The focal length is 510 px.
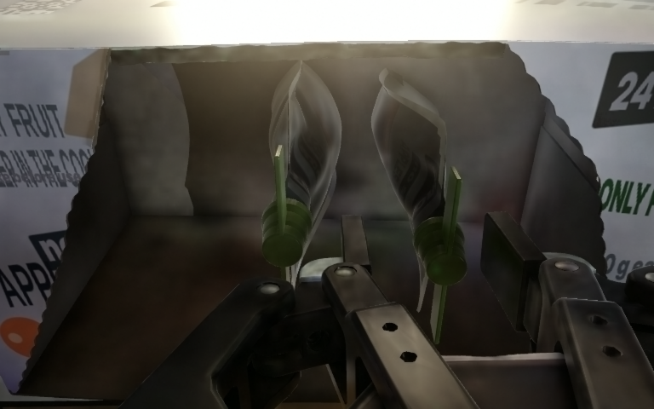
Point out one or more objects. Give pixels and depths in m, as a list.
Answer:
- pouch (421, 148): 0.189 m

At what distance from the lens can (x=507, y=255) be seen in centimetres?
14.4

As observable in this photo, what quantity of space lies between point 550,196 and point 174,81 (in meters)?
0.206

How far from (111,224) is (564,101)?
24.3 cm

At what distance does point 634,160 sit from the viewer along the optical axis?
14.0 cm

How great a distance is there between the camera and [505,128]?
0.912ft

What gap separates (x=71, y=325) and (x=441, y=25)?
0.674 feet

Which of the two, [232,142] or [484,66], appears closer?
[484,66]

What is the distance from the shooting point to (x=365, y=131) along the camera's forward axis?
0.925ft

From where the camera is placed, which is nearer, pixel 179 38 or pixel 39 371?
pixel 179 38

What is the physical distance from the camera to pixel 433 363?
8.4 centimetres

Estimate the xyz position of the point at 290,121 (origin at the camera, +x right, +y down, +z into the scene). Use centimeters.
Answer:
(-1.2, -2.7, 16.3)

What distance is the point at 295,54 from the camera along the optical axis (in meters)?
0.129

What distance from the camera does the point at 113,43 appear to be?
0.133 meters

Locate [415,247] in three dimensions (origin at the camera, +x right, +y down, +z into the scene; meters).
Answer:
(0.030, 0.015, 0.174)

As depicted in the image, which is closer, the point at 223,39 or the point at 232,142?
the point at 223,39

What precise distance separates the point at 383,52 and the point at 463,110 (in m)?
0.158

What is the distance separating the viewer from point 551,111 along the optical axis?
261 millimetres
